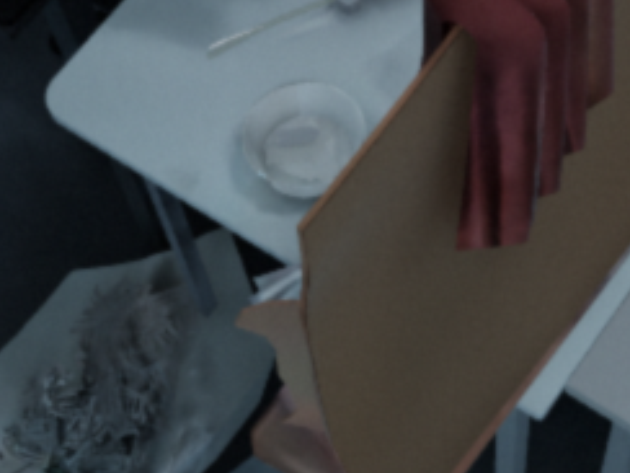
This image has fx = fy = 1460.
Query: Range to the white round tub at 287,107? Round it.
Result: 1.5 metres
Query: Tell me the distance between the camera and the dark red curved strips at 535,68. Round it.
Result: 0.8 metres
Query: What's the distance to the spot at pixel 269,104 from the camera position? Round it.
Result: 1.5 metres
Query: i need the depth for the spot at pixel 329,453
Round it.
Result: 1.3 metres
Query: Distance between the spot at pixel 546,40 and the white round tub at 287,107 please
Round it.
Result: 0.7 metres
